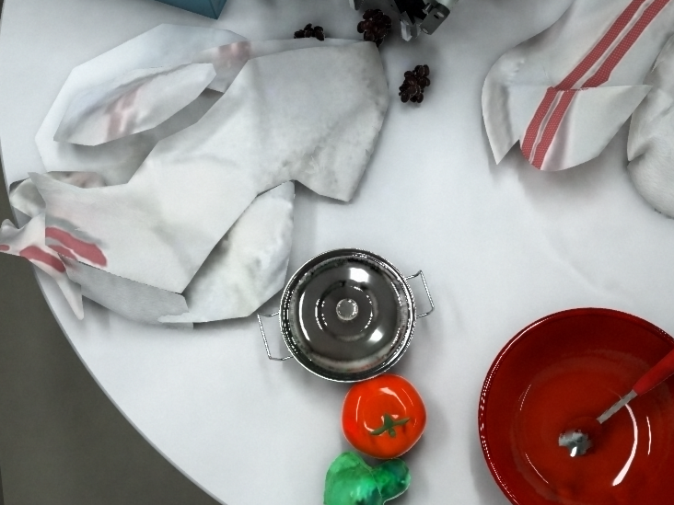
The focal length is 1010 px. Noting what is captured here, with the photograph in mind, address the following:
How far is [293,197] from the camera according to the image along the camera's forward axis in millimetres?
775

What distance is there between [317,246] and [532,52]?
0.773 feet

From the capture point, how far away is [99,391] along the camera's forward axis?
1517mm

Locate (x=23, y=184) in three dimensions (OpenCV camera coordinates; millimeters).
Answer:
(-248, -54, 798)

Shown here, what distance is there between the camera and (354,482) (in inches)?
27.50

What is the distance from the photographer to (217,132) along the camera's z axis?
2.524 feet

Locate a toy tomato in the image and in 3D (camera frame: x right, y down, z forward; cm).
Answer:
(378, 418), at (2.9, 11.7, 71.8)

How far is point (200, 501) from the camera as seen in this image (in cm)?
146.7

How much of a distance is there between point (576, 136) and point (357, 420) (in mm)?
265

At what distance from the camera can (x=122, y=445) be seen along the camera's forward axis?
4.902ft

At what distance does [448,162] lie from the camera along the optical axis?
0.806 metres

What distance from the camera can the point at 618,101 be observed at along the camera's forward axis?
74.9cm

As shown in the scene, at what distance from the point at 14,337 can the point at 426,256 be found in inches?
37.49

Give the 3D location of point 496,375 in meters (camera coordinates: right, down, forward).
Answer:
(0.111, 0.086, 0.709)

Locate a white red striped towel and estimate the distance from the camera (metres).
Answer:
[192,160], 0.770 metres

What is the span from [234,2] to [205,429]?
356 millimetres

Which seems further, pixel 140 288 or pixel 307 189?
pixel 307 189

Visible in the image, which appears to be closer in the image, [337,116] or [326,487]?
[326,487]
